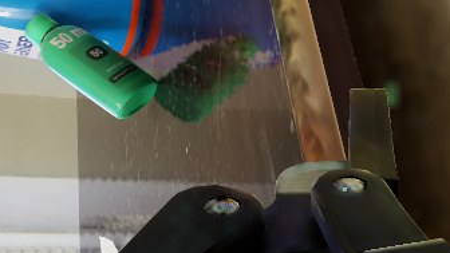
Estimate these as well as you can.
Is the breadth of the small green bottle @ (71, 55) smaller than 8.2 cm? True or false? True.
From where this photo was taken, how far away is the small green bottle @ (71, 55)? Roughly 56.3 cm.
how long is the thing, the small green bottle @ (71, 55) Roughly 8.3 cm.
